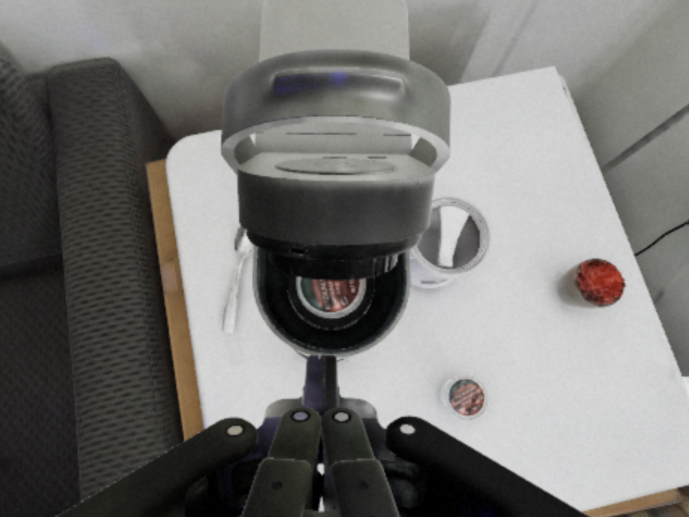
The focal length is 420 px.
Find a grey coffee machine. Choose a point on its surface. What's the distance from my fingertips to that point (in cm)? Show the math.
Where the fingertips would meet: at (321, 378), depth ≈ 16.8 cm
Grey coffee machine: at (304, 111), depth ≈ 16.0 cm
Forward = object depth − fingertip depth = 16.0 − 16.8 = -0.8 cm
Right of the fingertips ≈ -0.7 cm
Down from the fingertips ≈ -10.3 cm
Distance = √(forward² + right² + down²) = √((-0.8)² + (-0.7)² + (-10.3)²) = 10.4 cm
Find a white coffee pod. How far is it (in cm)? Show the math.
Location: (462, 389)
Edges: (449, 379), (482, 412)
Apparent size = √((482 − 449)² + (412 − 379)²) = 47 px
Physical size ≈ 5.3 cm
Distance = focal length × physical size ÷ apparent size = 420 × 5.3 ÷ 47 = 47.4 cm
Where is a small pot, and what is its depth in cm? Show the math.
Location: (607, 286)
Edges: (590, 258), (590, 308)
Apparent size = 308 − 258 = 50 px
Physical size ≈ 6.2 cm
Distance = focal length × physical size ÷ apparent size = 420 × 6.2 ÷ 50 = 52.1 cm
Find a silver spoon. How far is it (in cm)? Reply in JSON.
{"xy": [230, 313], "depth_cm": 55.1}
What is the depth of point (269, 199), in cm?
18.1
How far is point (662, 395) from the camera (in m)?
0.537
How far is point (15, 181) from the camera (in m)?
0.648
